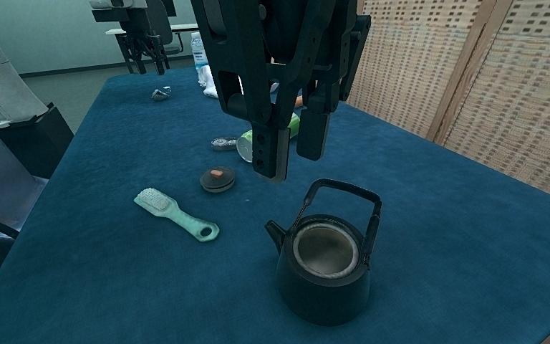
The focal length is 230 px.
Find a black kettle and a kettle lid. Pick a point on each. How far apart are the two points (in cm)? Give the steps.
Black kettle: pixel (334, 253), depth ≈ 26.2 cm
Kettle lid: pixel (226, 179), depth ≈ 36.9 cm
Gap in the image plane ≈ 16.9 cm
Depth gap = 36.9 - 26.2 = 10.7 cm
Straight-line distance = √(gap in the image plane² + depth gap²) = √(16.9² + 10.7²) = 20.0 cm
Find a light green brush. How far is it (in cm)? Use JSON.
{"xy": [158, 200], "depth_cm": 33.5}
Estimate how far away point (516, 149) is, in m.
0.573
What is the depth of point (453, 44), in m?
0.648
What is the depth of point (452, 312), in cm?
21.3
